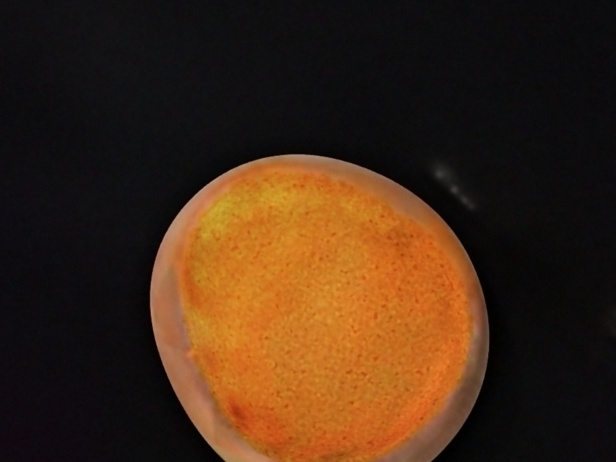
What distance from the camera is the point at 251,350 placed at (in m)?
0.380

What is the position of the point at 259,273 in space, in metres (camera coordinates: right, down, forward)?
(-0.014, 0.013, 0.386)

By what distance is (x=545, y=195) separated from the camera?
400mm

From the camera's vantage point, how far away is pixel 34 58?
40.7 centimetres

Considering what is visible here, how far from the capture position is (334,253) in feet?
1.272

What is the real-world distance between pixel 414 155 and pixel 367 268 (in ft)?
0.136

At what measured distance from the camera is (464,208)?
15.70 inches

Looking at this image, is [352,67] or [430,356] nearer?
[430,356]

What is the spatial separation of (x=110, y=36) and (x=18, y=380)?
112 mm

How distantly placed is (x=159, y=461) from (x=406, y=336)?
0.082m

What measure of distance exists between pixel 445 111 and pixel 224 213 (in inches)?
3.12

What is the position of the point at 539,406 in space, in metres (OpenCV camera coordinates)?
(0.070, 0.053, 0.386)

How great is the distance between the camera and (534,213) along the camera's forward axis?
0.399m

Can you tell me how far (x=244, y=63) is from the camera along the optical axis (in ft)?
1.338

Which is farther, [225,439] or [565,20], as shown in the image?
[565,20]

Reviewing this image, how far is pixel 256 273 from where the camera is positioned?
0.386 m
